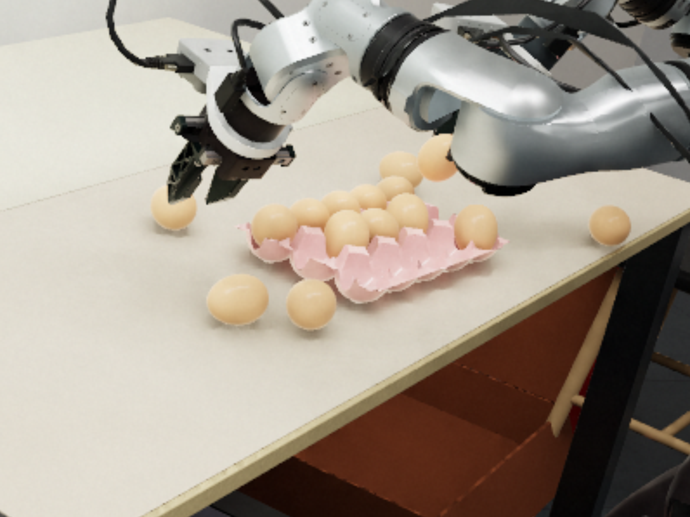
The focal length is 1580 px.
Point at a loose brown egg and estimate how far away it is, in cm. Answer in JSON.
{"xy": [243, 290], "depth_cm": 119.7}
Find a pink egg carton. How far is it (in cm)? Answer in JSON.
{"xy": [404, 268], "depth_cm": 138.5}
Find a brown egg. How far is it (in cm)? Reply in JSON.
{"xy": [358, 235], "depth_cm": 134.2}
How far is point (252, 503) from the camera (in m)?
2.251
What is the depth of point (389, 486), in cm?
273.3
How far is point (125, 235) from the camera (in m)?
1.358
